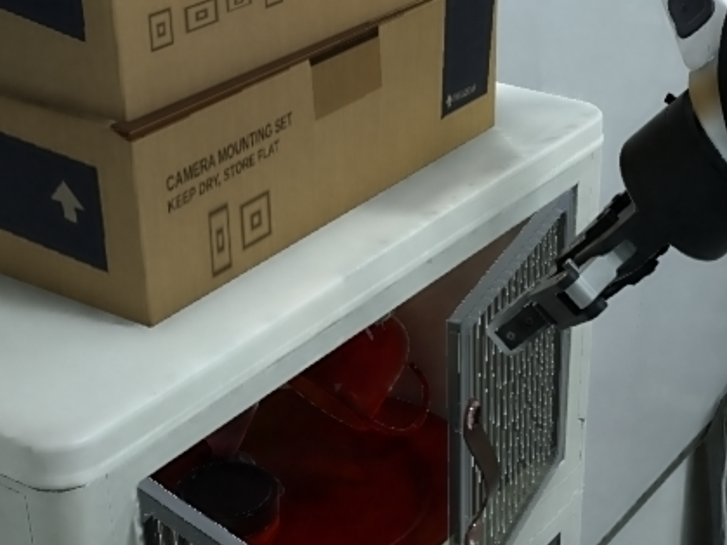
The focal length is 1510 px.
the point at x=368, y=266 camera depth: 756 mm
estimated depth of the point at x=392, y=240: 775 mm
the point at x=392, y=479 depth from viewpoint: 1062 mm
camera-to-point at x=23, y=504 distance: 630 mm
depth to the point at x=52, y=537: 631 mm
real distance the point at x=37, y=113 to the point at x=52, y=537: 188 mm
